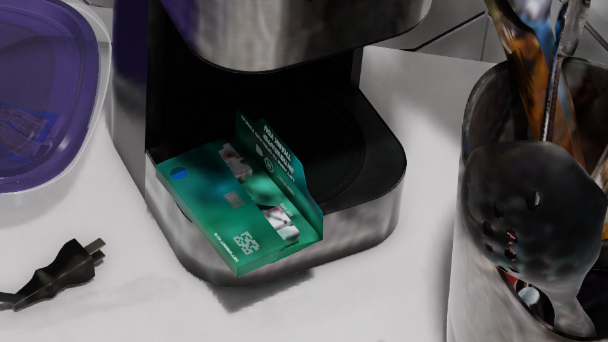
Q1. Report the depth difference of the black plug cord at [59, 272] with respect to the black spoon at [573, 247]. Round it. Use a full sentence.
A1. Behind the black spoon at [573, 247], at a greater camera distance, sits the black plug cord at [59, 272], by 0.3 meters.

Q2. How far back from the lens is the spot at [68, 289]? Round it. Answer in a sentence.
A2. The distance between the camera and the spot at [68, 289] comes out to 1.2 meters.

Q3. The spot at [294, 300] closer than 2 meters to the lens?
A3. yes

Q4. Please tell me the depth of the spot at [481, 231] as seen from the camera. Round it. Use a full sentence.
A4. In this image, the depth of the spot at [481, 231] is roughly 0.9 meters.

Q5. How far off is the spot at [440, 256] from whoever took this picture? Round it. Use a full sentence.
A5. In camera coordinates, the spot at [440, 256] has a depth of 1.3 meters.

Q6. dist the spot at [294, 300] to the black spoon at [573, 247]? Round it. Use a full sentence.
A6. The spot at [294, 300] and the black spoon at [573, 247] sit about 0.4 meters from each other.

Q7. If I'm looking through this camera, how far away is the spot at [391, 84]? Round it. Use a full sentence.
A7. The camera sees the spot at [391, 84] at a depth of 1.4 meters.

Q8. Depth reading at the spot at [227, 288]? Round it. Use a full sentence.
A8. Relative to the camera, the spot at [227, 288] sits at a depth of 1.2 meters.

